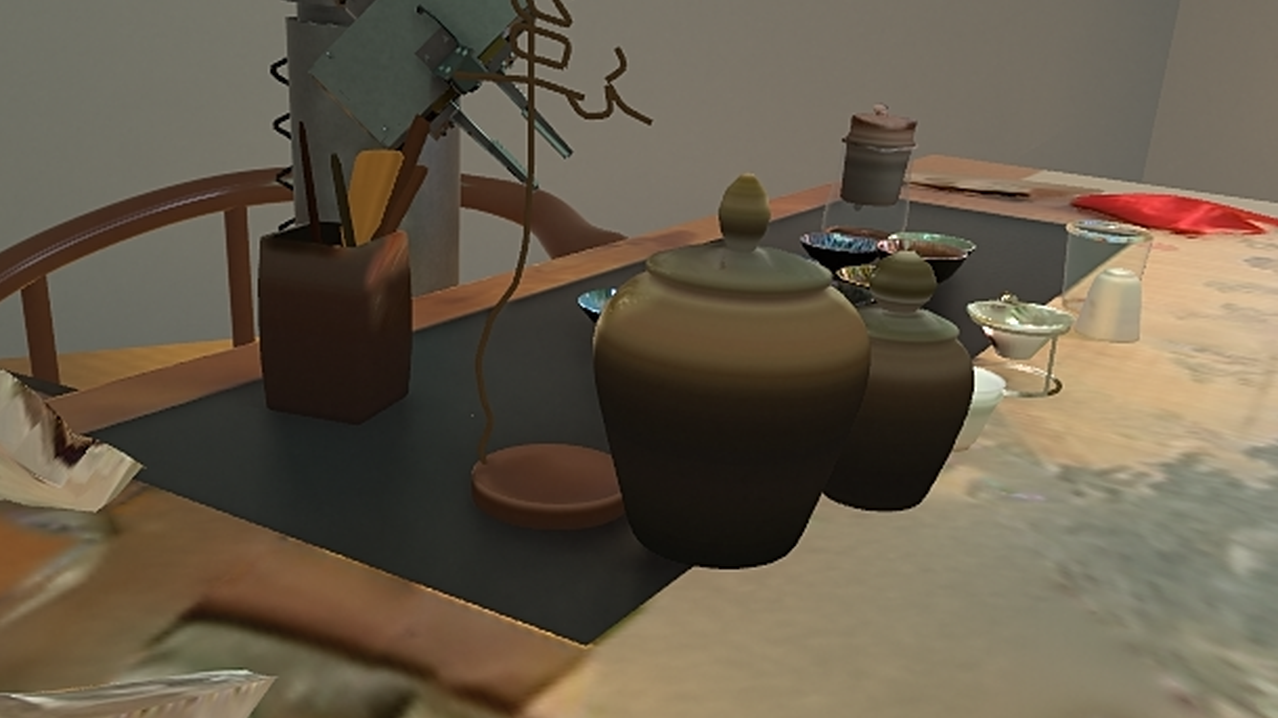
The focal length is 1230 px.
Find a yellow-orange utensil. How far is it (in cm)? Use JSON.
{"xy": [371, 185], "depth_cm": 67.7}
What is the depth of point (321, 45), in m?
1.087
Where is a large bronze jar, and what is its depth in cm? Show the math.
Location: (751, 384)
Edges: (601, 412), (848, 435)
Apparent span = sqrt((848 - 601)^2 + (435 - 412)^2) = 248 px
Physical span ≈ 11.3 cm
Depth = focal length * physical span / apparent span = 1230 * 11.3 / 248 = 56.0 cm
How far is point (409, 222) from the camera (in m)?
1.153
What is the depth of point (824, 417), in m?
0.542
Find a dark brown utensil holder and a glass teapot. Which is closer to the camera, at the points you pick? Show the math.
Dark brown utensil holder: at (342, 333), depth ≈ 70.6 cm
Glass teapot: at (883, 197), depth ≈ 128.9 cm
Comparison: 70.6 < 128.9
Closer: dark brown utensil holder
